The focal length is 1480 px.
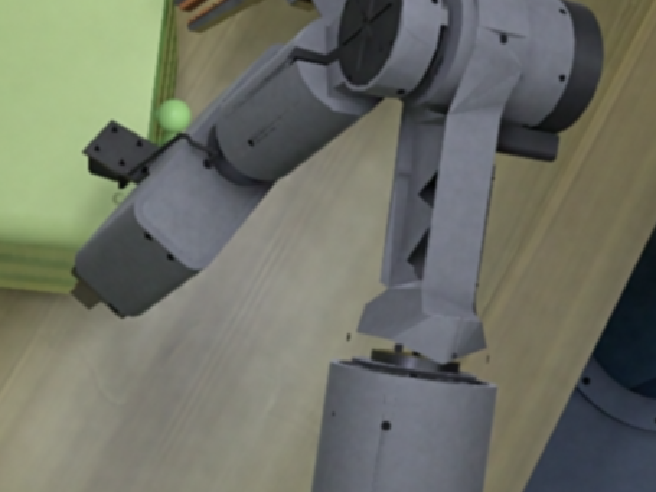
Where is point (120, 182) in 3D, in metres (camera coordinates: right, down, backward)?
(-0.110, -0.034, -0.787)

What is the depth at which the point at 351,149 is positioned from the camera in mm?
1140

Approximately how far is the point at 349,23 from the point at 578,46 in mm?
97

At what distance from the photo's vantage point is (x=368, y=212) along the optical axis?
44.57 inches

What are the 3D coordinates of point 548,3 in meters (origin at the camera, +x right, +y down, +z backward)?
(0.094, -0.103, -0.627)

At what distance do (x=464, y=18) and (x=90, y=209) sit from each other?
36.0cm

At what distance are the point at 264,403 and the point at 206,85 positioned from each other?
0.247 meters

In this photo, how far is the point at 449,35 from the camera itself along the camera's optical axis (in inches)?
23.81

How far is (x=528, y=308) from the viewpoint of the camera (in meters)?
1.129

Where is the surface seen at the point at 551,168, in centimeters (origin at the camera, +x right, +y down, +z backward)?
(17.3, -6.0, -115.1)

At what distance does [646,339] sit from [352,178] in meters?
0.438

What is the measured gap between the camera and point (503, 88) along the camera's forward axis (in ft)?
2.008

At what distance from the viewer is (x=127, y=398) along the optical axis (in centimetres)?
109.0

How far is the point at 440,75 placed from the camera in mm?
607

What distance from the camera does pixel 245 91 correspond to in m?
0.679

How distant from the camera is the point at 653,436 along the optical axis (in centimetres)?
159.0
